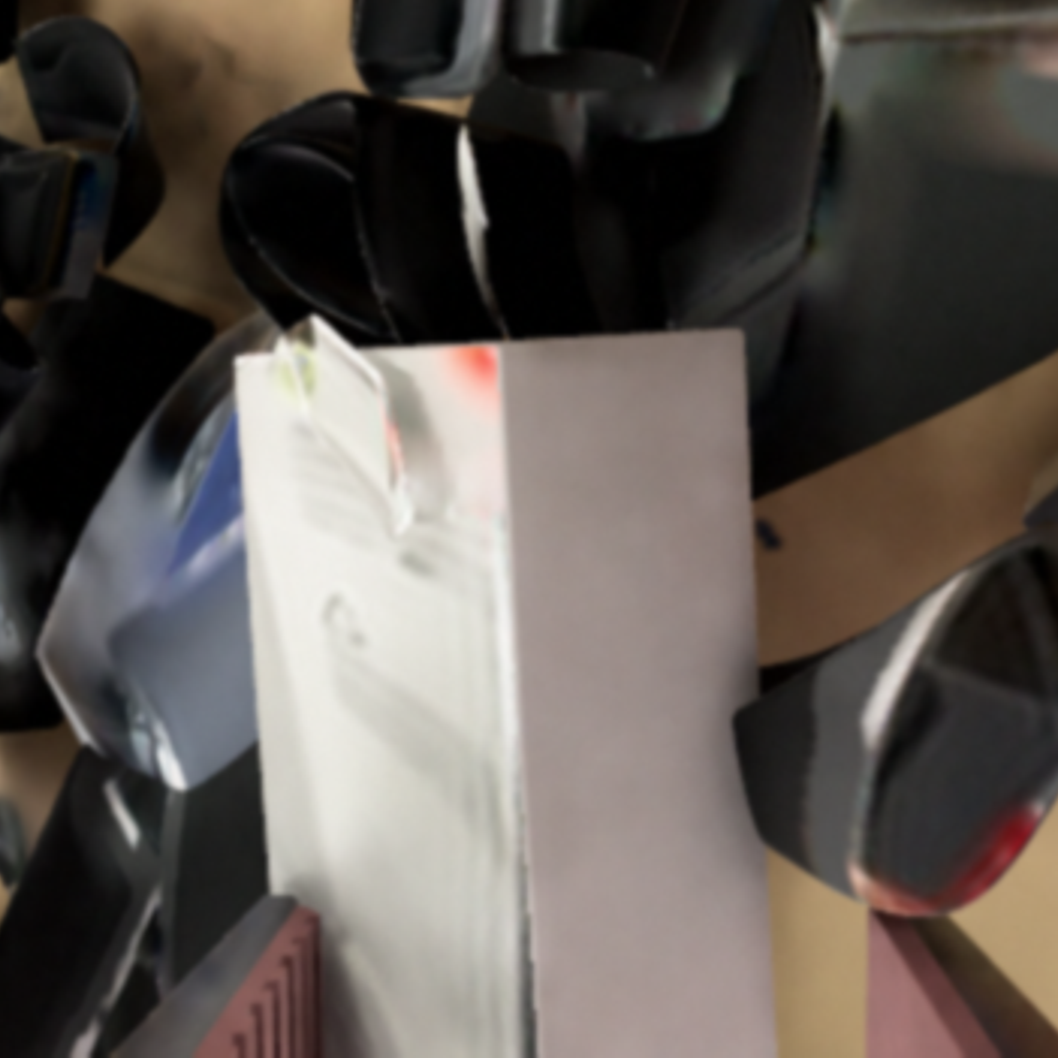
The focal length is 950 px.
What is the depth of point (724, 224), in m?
0.129
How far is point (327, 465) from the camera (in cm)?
9.2
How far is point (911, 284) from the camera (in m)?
0.115
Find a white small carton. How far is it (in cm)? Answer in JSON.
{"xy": [580, 848], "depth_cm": 8.2}
